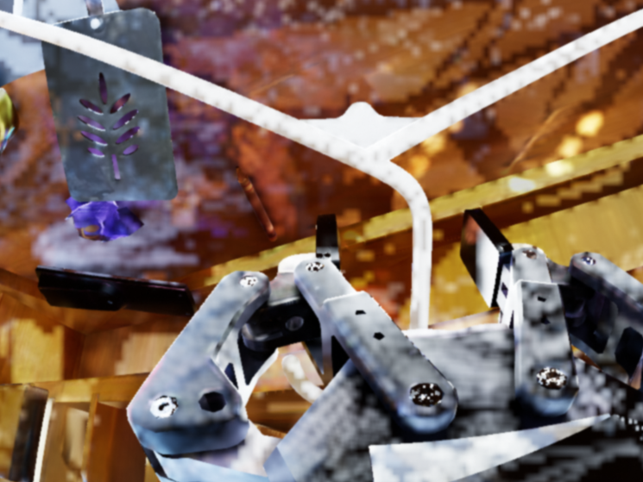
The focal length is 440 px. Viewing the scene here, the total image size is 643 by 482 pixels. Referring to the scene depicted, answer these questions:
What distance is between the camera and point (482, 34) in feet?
0.712

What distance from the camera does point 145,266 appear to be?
1.423 ft

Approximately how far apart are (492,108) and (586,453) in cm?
26.3

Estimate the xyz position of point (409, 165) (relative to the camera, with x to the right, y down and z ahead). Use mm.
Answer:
(63, -55, 310)

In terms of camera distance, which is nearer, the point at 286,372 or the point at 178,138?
the point at 286,372

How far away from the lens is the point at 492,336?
0.317 feet

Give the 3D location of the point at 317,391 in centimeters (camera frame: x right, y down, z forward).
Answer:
(-0.2, 6.3, 17.8)

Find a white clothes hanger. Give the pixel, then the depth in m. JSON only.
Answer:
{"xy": [348, 143], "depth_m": 0.155}

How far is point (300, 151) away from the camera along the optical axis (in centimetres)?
29.9

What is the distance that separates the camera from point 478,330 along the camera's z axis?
0.099m

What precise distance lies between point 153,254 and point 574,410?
40.4cm

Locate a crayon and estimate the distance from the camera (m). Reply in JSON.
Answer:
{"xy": [261, 215], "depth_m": 0.348}

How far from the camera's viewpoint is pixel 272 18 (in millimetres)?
213

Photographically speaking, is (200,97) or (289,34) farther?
(289,34)

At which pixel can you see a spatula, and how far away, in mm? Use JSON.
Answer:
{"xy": [91, 174], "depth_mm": 243}

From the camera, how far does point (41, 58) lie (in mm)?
218

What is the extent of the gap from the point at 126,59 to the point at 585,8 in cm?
23.9

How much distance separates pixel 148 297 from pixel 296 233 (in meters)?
0.177

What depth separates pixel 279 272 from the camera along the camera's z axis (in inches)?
5.20

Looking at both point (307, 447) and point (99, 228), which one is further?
point (99, 228)
